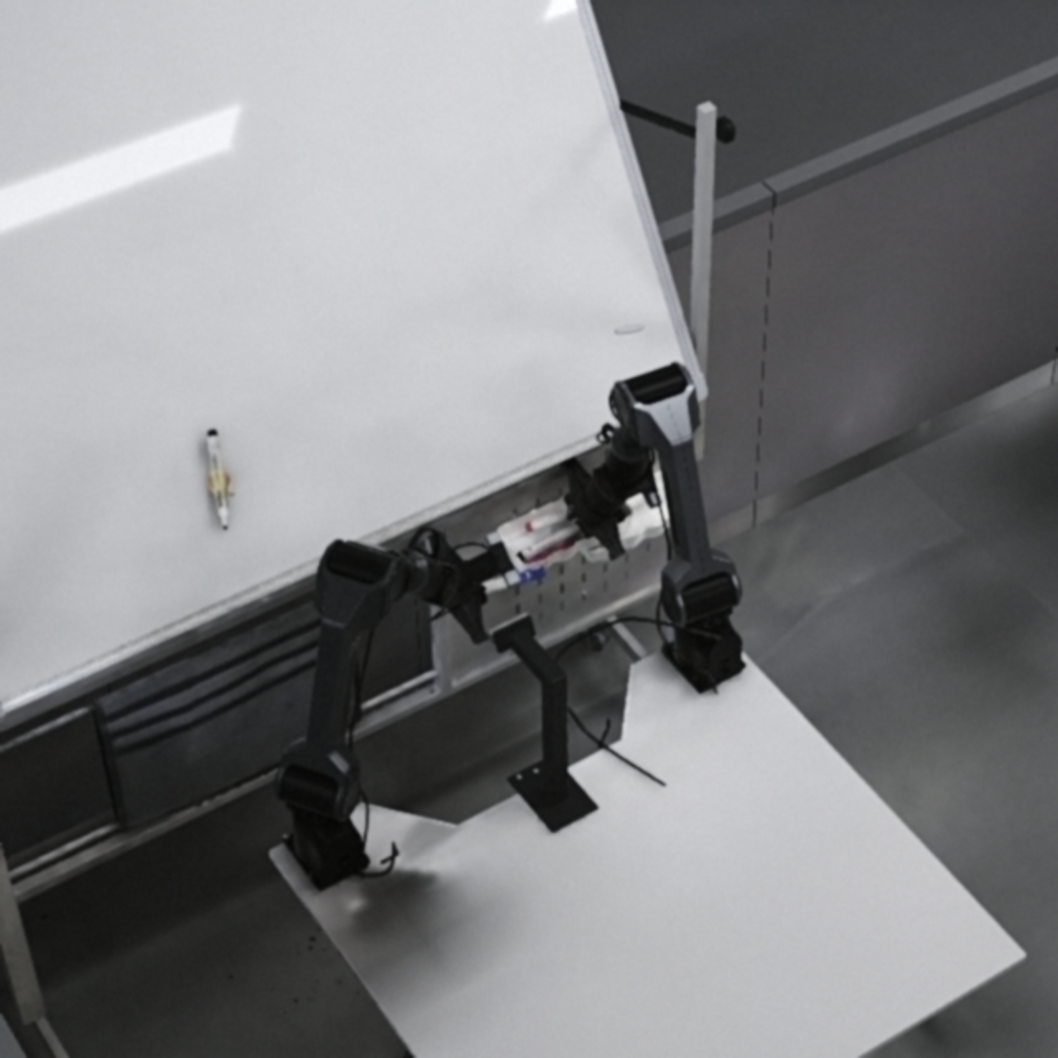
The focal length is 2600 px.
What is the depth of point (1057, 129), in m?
4.497
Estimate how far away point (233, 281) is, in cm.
347.5
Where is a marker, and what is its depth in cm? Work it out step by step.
Pixel: (222, 490)
Opposite edges: (206, 435), (228, 514)
Size in pixels = √((228 − 206)² + (514 − 435)²) = 82 px
Actual size ≈ 11.1 cm
Depth = focal length × actual size / size in pixels = 2600 × 11.1 / 82 = 352.0 cm
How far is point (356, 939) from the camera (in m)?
3.266
